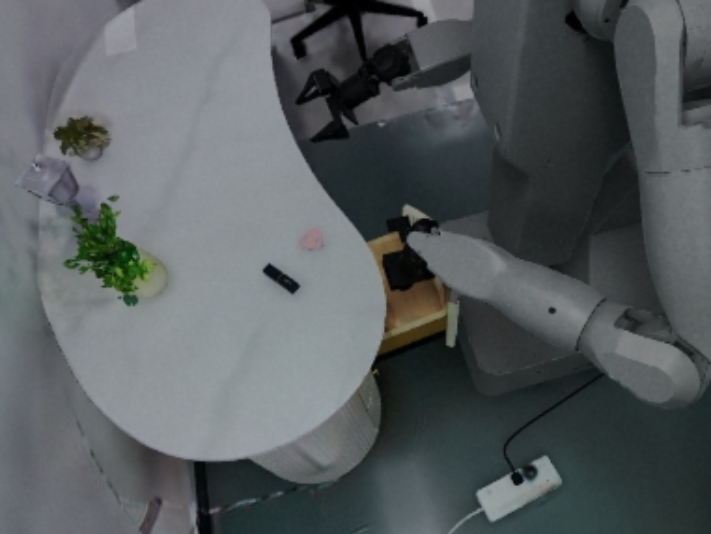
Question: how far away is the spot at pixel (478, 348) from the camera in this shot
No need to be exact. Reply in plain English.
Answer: The spot at pixel (478, 348) appears at a camera distance of 1.5 m.

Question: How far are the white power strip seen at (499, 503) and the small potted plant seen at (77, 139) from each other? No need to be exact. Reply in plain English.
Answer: Going straight from the white power strip seen at (499, 503) to the small potted plant seen at (77, 139) covers 1.3 m.

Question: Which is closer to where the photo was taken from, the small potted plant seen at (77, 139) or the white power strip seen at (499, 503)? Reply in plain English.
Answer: For the small potted plant seen at (77, 139) versus the white power strip seen at (499, 503), closer to the camera is the small potted plant.

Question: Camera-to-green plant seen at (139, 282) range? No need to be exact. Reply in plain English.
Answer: The image puts the green plant seen at (139, 282) at a depth of 1.1 m.

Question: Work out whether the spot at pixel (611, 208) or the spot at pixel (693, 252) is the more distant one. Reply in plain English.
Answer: Given the spot at pixel (611, 208) and the spot at pixel (693, 252), the farther one from the lens is the spot at pixel (611, 208).

